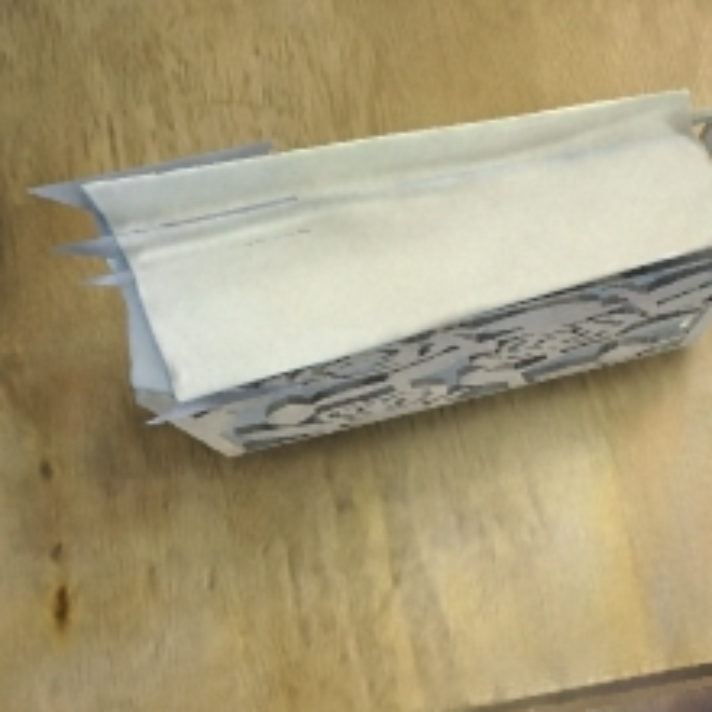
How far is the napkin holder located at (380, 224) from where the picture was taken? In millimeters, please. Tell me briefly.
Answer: 367 mm or so.
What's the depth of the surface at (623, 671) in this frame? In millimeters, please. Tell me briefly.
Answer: About 515 mm from the camera.
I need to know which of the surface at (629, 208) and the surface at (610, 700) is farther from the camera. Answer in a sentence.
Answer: The surface at (610, 700) is deeper.
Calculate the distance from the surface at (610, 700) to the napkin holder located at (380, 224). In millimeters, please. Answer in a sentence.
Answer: That's roughly 218 mm.
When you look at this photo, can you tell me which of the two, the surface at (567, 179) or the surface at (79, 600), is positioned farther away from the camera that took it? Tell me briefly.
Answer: the surface at (79, 600)
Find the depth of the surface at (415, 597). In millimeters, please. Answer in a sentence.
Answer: The camera is 525 mm from the surface at (415, 597).
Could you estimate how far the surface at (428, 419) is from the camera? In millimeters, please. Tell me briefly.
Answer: Looks like 534 mm.
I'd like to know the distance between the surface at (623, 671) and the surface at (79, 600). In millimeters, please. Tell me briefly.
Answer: Straight line: 177 mm.
